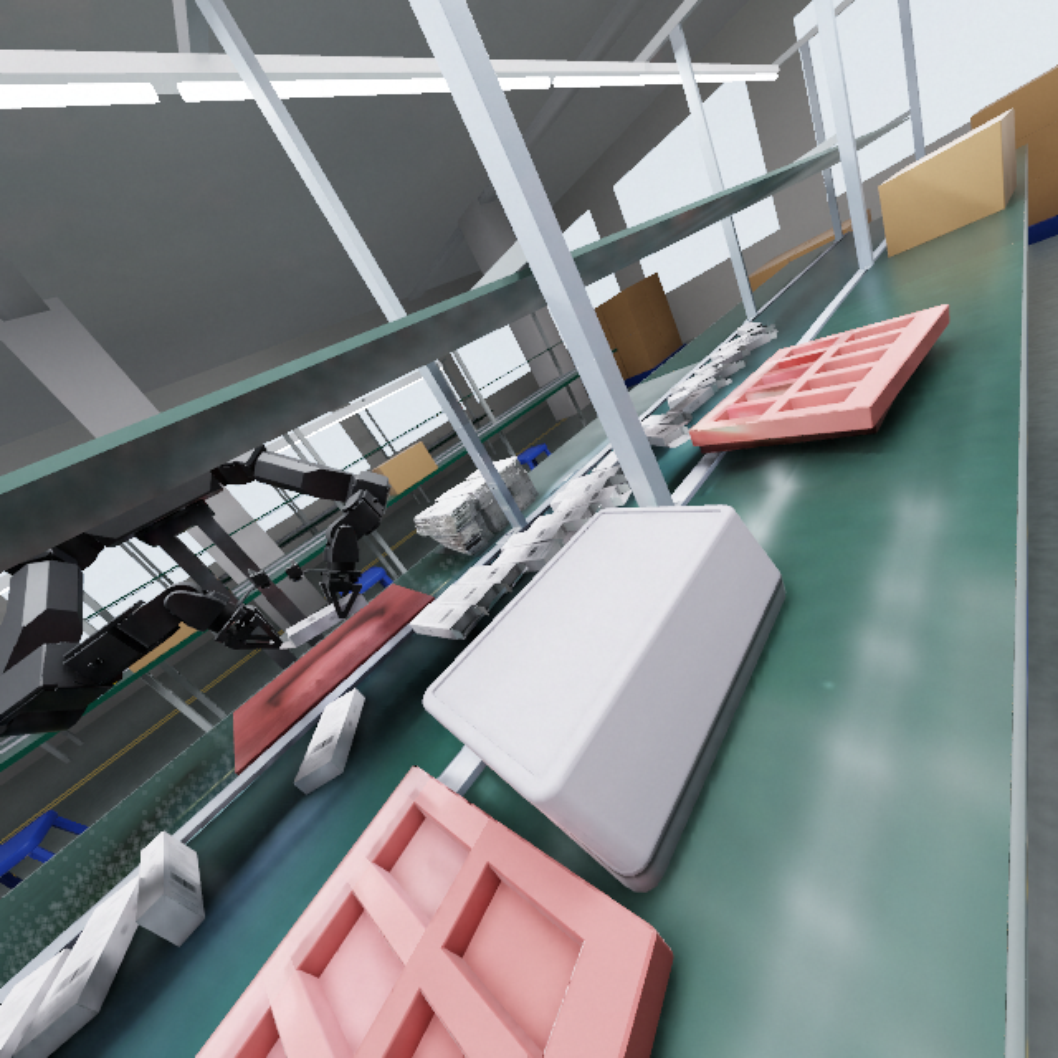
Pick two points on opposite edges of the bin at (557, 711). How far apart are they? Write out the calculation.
Physical size: about 25.6 cm
Edges: (538, 573), (723, 738)
Size in the image = sqrt((723 - 538)^2 + (738 - 573)^2) = 248 px
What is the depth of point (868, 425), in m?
0.56
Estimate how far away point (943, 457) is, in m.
0.50
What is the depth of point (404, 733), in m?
0.57
